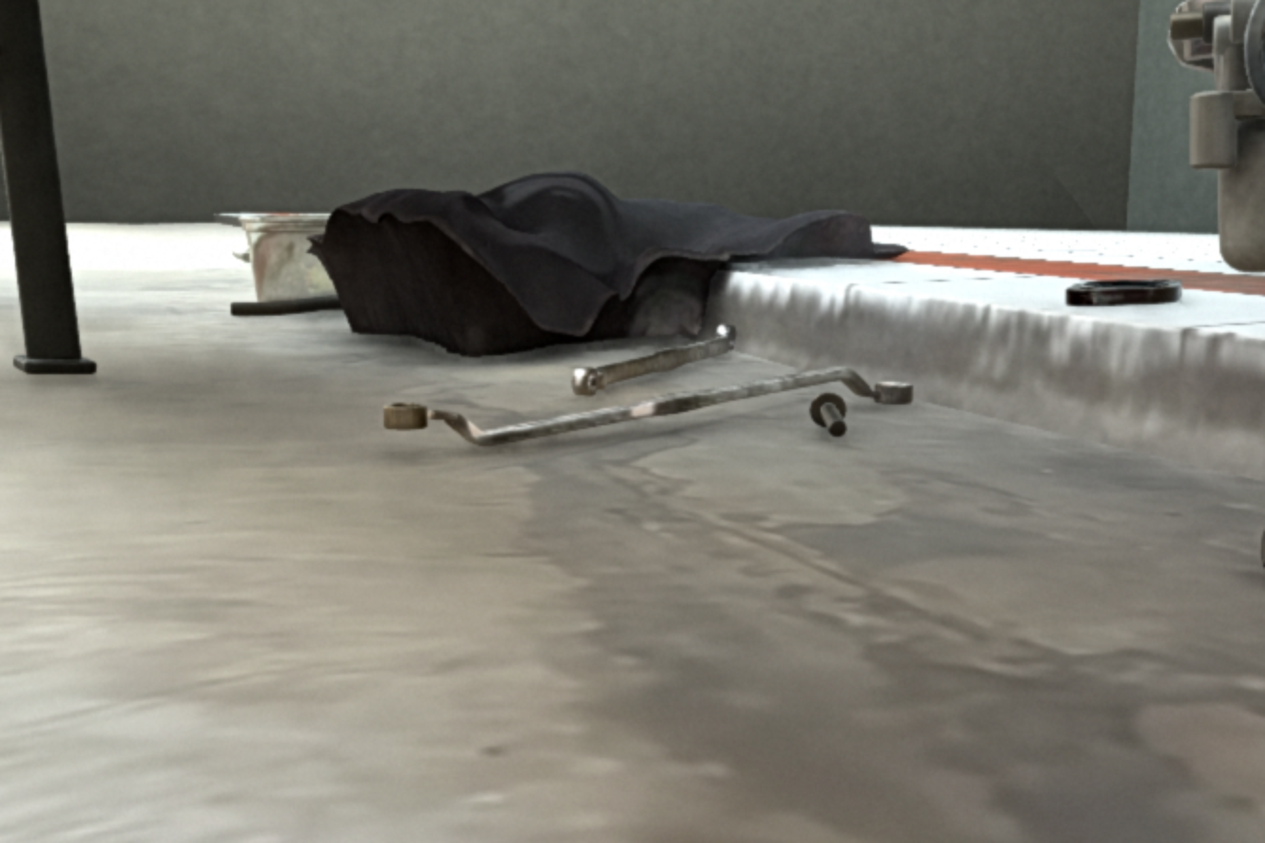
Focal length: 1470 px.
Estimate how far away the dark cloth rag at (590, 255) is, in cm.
75.5
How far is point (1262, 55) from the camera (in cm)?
28.6
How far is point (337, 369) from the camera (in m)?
0.65
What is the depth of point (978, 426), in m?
0.49
